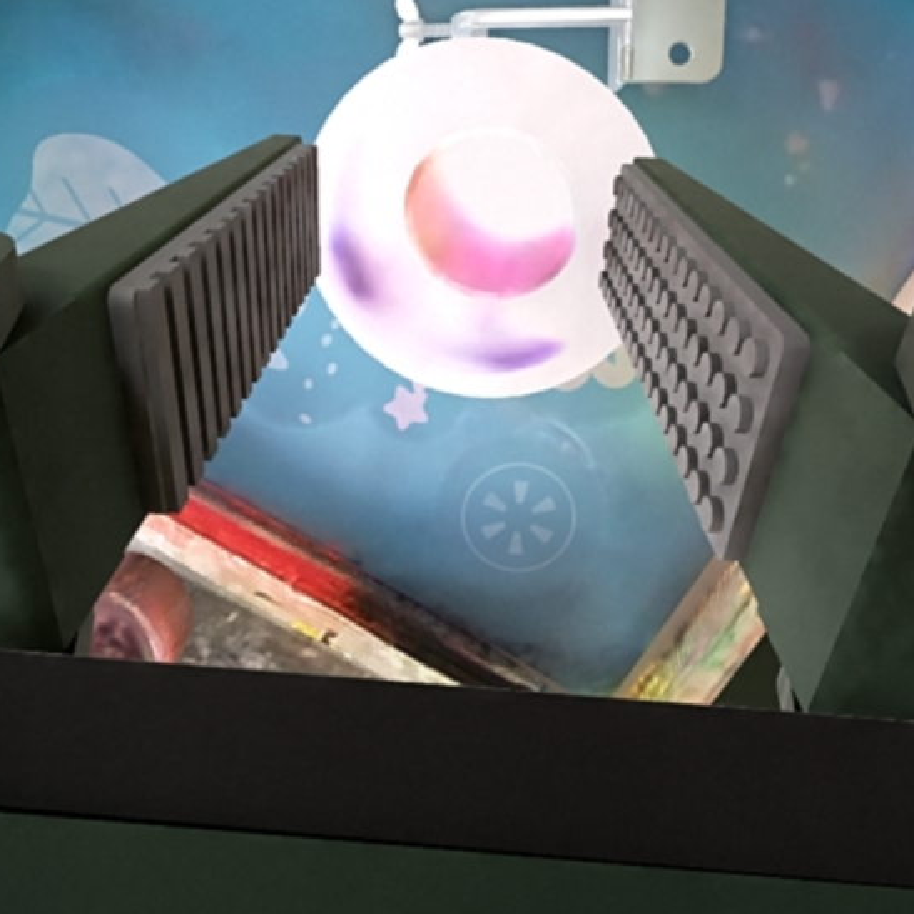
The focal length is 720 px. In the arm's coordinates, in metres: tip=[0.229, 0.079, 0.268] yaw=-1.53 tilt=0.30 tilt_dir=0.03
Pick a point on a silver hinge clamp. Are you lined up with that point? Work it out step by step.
Silver hinge clamp: pixel (644, 7)
Going straight down, the gripper lands at: (460, 238)
Offset right in the image ≈ 0.074 m
Offset up in the image ≈ 0.104 m
Image right, in the arm's axes = (cos(yaw), sin(yaw)) = (cos(-1.53), sin(-1.53)) = (0.041, -0.999)
Image up, in the arm's axes = (-sin(yaw), cos(yaw)) = (0.999, 0.041)
Move = offset right × image right + offset up × image up = 0.074 × (0.041, -0.999) + 0.104 × (0.999, 0.041) = (0.107, -0.070) m
New position = tip + move = (0.229, 0.079) + (0.107, -0.070) = (0.336, 0.009) m
Length of the move = √(0.107² + (-0.070)²) = 0.128 m
Lined up (within 0.02 m)? 0.128 ≥ 0.02, so no
